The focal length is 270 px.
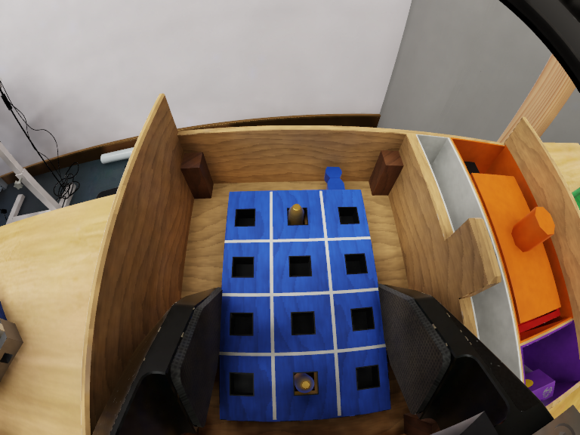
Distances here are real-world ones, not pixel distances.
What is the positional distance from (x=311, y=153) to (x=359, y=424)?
0.122 metres

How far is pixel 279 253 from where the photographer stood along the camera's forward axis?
105 millimetres

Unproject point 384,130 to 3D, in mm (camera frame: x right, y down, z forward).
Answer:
(43, -40, 113)

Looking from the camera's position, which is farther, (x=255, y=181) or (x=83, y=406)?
(x=255, y=181)

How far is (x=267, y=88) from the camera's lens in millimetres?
927

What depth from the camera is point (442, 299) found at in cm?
8.6

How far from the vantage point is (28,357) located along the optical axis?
8.7 centimetres

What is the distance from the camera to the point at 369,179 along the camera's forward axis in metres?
0.143

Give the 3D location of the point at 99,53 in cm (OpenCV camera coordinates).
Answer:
(-65.2, -55.9, 64.2)

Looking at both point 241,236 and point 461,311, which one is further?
point 241,236

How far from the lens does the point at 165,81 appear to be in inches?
32.21

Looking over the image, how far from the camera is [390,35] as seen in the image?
29.83 inches

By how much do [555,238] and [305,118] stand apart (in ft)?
3.510

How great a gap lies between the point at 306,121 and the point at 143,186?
1.080 meters

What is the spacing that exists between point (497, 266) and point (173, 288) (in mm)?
117

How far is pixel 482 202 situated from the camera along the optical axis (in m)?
0.099

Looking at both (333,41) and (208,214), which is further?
(333,41)
